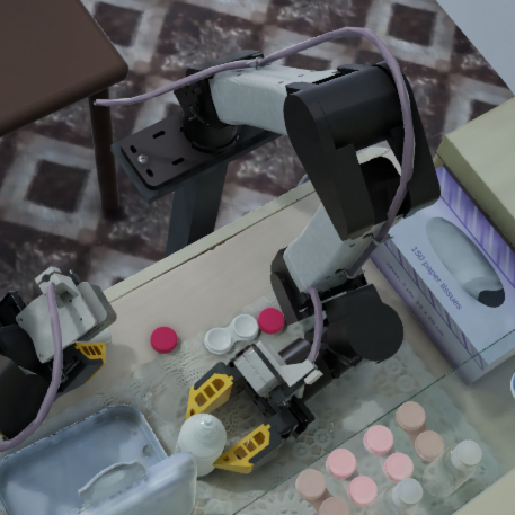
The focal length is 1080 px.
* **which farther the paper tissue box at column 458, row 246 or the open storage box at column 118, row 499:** the paper tissue box
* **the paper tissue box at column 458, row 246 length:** 98 millimeters
